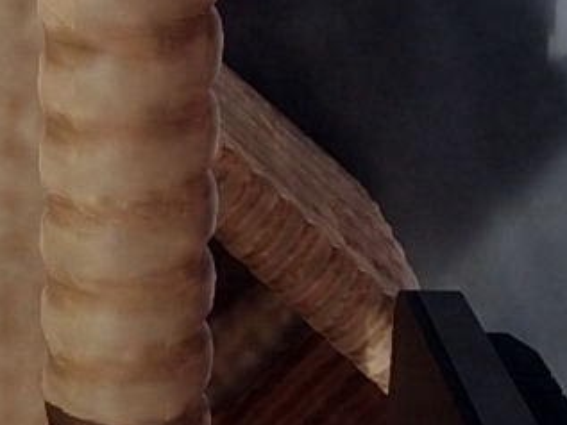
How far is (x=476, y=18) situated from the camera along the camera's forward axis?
14.02 inches

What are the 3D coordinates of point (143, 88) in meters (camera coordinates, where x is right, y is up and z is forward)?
(-0.010, 0.009, 0.099)

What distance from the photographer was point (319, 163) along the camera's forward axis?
336 millimetres

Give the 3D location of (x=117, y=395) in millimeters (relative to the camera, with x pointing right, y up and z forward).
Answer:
(-14, -15, 108)

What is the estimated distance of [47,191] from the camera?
105 millimetres

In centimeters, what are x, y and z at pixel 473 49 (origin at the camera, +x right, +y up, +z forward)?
(5.0, 4.4, 35.9)

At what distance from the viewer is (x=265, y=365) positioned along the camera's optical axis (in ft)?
1.235

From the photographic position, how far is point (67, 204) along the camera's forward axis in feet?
0.342

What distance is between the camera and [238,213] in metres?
0.237

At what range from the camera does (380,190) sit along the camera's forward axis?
0.370m

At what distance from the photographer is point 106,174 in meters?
0.101

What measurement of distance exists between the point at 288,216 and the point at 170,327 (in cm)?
13.3

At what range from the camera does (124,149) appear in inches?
3.96
